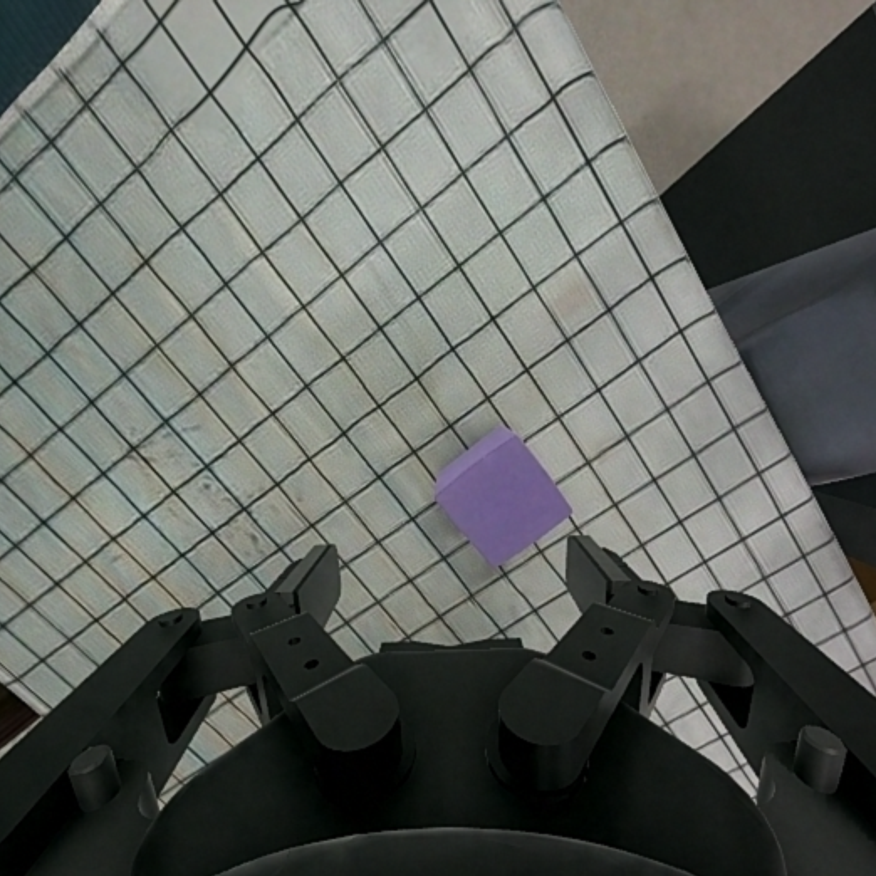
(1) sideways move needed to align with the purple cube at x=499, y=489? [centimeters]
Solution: It's 3.2 cm right.
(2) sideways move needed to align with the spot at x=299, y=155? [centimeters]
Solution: It's 10.7 cm left.
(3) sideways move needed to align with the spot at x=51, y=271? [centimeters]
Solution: It's 30.1 cm left.
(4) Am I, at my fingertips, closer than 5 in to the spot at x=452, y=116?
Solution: no
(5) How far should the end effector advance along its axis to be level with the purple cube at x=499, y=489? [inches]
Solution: 4.4 in along the approach axis.
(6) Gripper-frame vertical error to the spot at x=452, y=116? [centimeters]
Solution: It's 24.4 cm up in the gripper's frame.
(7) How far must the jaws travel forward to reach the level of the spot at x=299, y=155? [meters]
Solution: That'd be 0.181 m.
